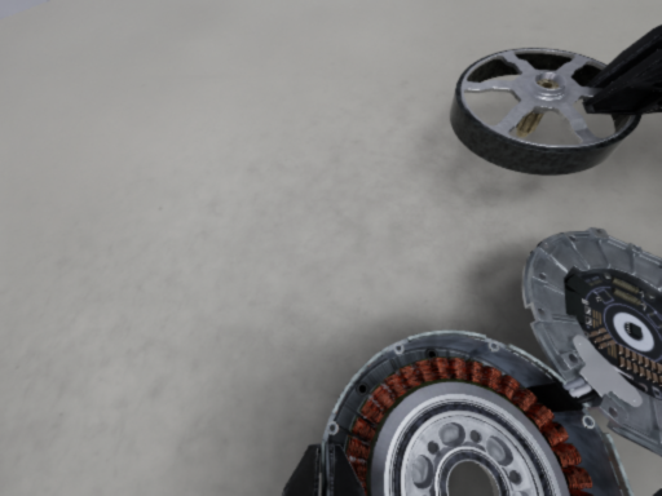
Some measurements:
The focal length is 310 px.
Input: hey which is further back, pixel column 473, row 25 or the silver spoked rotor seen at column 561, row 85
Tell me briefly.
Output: Looks like pixel column 473, row 25.
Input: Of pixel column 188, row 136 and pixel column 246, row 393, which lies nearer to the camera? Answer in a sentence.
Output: Pixel column 246, row 393 is the nearer one.
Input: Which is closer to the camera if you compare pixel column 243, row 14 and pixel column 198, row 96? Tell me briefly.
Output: pixel column 198, row 96
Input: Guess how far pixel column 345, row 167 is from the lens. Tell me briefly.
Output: 23.9cm.
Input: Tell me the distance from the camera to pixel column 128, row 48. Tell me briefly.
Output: Estimated at 37.0cm.
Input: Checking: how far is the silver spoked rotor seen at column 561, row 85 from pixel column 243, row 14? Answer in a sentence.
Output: The distance is about 37.2cm.
